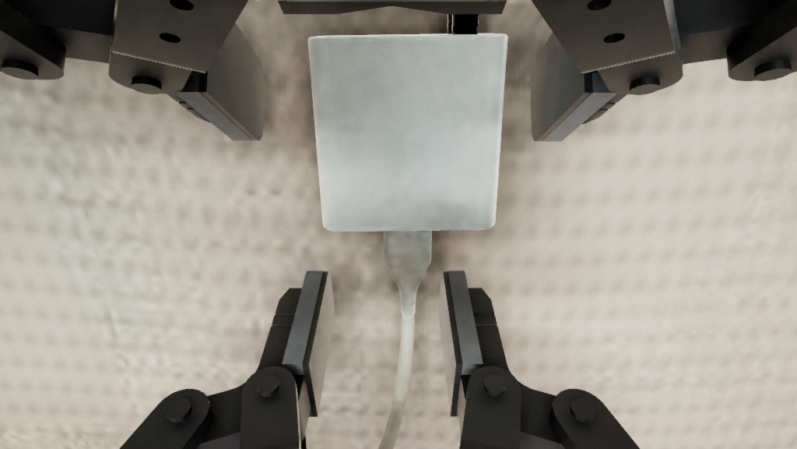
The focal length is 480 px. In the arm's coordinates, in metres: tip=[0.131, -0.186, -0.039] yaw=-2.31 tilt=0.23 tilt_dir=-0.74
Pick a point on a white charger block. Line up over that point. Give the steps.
White charger block: pixel (396, 98)
Going straight down, the gripper lands at: (387, 270)
Gap right in the picture ≈ 0.003 m
Gap up in the picture ≈ 0.064 m
Picture right, in the arm's axes = (cos(yaw), sin(yaw)) = (cos(-2.31), sin(-2.31)) = (-0.674, -0.739)
Picture up, in the arm's axes = (-sin(yaw), cos(yaw)) = (0.739, -0.674)
Move = gap right × picture right + gap up × picture up = 0.003 × (-0.674, -0.739) + 0.064 × (0.739, -0.674) = (0.045, -0.045) m
New position = tip + move = (0.131, -0.186) + (0.045, -0.045) = (0.176, -0.231) m
Distance to move = √(0.045² + (-0.045)²) = 0.064 m
Lined up to begin with (within 0.02 m)? 0.064 ≥ 0.02, so no
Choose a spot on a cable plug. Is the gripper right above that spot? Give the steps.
Cable plug: pixel (410, 248)
Going straight down, the gripper lands at: (387, 270)
Gap right in the picture ≈ 0.007 m
Gap up in the picture ≈ 0.017 m
Picture right, in the arm's axes = (cos(yaw), sin(yaw)) = (cos(-2.31), sin(-2.31)) = (-0.674, -0.739)
Picture up, in the arm's axes = (-sin(yaw), cos(yaw)) = (0.739, -0.674)
Move = gap right × picture right + gap up × picture up = 0.007 × (-0.674, -0.739) + 0.017 × (0.739, -0.674) = (0.008, -0.017) m
New position = tip + move = (0.131, -0.186) + (0.008, -0.017) = (0.139, -0.203) m
Distance to move = √(0.008² + (-0.017)²) = 0.019 m
Lined up (within 0.02 m)? 0.019 < 0.02, so yes
